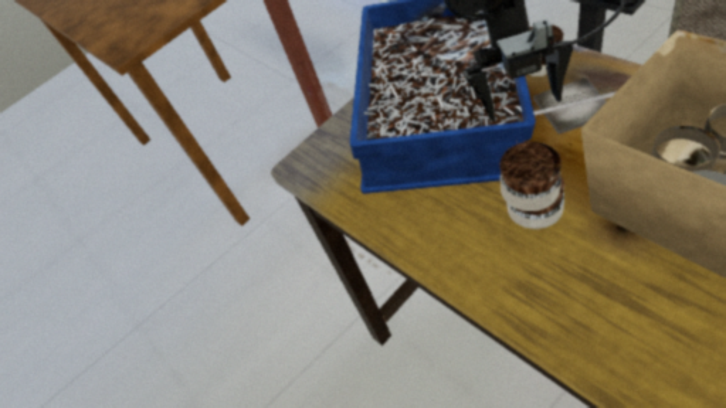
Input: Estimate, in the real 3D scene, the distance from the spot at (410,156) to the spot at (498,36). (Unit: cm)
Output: 24.4
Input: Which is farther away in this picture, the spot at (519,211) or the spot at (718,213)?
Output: spot at (519,211)
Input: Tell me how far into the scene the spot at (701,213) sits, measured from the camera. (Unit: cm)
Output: 67.8
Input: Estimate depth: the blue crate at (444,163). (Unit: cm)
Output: 90.4
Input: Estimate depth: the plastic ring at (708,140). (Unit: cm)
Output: 79.4
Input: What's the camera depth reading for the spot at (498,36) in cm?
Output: 74.0
